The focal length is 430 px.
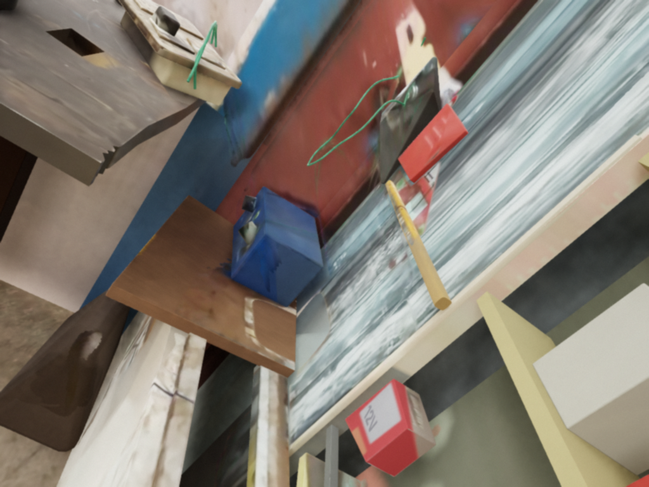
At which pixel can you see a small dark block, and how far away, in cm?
(161,18), 55.6 cm

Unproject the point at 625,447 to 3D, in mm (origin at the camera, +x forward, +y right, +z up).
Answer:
(329, 230, -156)

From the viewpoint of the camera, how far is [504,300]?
27.39 inches

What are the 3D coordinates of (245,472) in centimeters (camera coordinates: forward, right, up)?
(65.0, -11.9, -34.5)

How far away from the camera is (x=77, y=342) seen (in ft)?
2.463

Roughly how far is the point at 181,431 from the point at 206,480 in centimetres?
29.9

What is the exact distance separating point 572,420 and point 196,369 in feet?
1.492

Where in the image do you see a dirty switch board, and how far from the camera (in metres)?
(189, 58), 0.567 metres

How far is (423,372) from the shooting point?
0.765m

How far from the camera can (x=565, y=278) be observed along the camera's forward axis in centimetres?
61.8

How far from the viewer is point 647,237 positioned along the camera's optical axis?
544 millimetres

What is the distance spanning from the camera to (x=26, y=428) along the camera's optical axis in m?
0.774

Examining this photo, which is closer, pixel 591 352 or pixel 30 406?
pixel 591 352

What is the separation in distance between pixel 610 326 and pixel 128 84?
1.830 feet

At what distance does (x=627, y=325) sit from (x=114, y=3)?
824mm

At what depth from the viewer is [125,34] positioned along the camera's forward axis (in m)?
0.632

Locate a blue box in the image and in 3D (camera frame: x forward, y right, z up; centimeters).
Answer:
(265, 229), at (72.0, -9.9, 2.4)

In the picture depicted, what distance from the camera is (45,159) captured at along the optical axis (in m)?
0.368

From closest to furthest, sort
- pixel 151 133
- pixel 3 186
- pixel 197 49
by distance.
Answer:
pixel 151 133, pixel 197 49, pixel 3 186

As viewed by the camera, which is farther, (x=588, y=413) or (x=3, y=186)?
(x=3, y=186)
